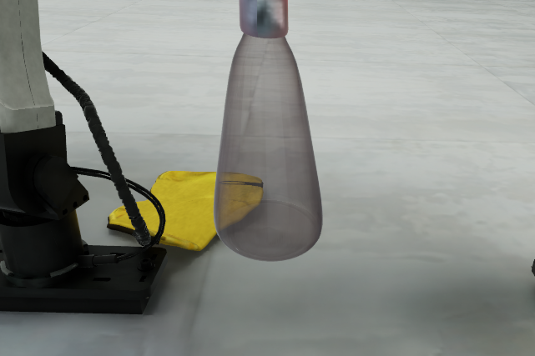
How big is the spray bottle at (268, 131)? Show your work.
True span ≈ 15.9 cm
Edge pixels: (268, 38), (268, 261)
Span in pixels = 261 - 38 = 223 px
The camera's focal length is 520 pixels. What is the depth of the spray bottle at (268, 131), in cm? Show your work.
Distance = focal length · true span / span in pixels = 520 · 15.9 / 223 = 37.1 cm
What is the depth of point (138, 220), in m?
0.42
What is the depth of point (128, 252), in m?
0.50
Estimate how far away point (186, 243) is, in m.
0.52
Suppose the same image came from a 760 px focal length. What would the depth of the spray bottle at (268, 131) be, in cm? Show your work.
Distance = focal length · true span / span in pixels = 760 · 15.9 / 223 = 54.2 cm
